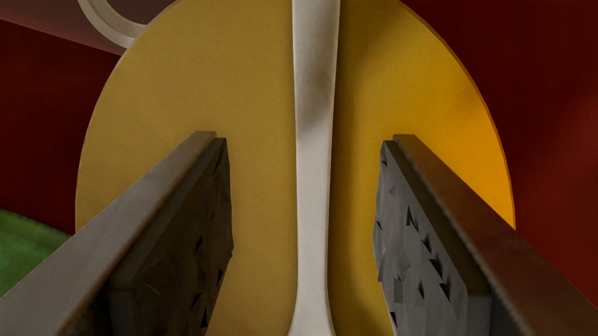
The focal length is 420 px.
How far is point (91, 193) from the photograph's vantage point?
0.107 meters

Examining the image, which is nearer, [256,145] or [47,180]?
[256,145]

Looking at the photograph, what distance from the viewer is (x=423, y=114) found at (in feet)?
0.338

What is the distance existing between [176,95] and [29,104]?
10.4 cm

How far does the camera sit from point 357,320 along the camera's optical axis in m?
0.110

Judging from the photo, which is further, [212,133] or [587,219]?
[587,219]

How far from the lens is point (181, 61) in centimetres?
10.3

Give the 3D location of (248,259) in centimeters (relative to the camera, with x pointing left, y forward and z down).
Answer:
(1.3, 10.8, 2.4)

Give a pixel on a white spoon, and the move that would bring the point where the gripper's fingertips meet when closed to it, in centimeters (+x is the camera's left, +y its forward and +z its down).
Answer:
(315, 200), offset (-0.3, 1.9, 0.2)

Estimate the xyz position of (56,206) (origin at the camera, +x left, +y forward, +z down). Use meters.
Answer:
(0.102, 0.175, 0.016)

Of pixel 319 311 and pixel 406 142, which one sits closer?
pixel 406 142

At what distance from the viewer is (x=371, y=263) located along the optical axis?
0.353 ft

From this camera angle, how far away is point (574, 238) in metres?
0.172

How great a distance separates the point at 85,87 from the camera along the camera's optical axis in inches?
6.65

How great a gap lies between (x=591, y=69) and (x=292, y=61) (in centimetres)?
13.4

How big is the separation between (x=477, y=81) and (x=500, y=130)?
0.071 ft

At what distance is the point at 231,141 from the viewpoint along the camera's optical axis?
105 millimetres

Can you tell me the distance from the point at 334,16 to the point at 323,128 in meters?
0.026
